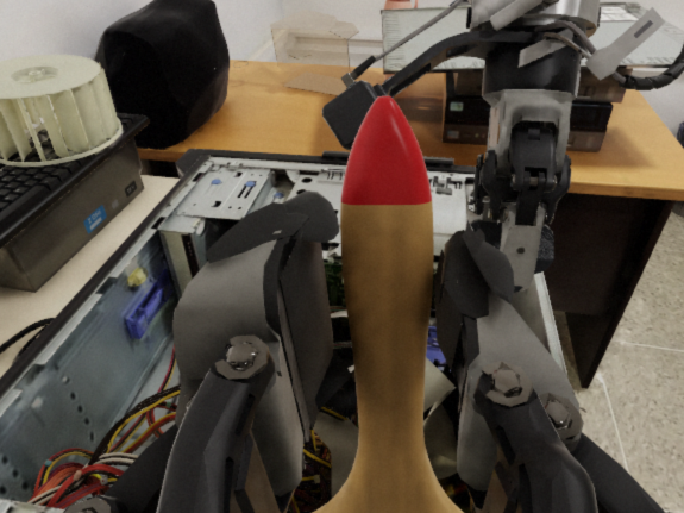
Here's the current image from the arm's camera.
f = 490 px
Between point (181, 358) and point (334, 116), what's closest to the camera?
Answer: Point (181, 358).
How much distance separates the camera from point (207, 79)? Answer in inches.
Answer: Around 39.9 inches.
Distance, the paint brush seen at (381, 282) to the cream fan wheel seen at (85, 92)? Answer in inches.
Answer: Around 29.6 inches.
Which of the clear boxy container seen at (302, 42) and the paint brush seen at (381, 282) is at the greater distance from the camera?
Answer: The clear boxy container.
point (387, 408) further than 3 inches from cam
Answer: Yes.
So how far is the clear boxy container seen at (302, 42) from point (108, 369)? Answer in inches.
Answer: Around 38.3 inches.
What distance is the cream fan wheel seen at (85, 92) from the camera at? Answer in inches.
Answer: Around 28.2 inches.
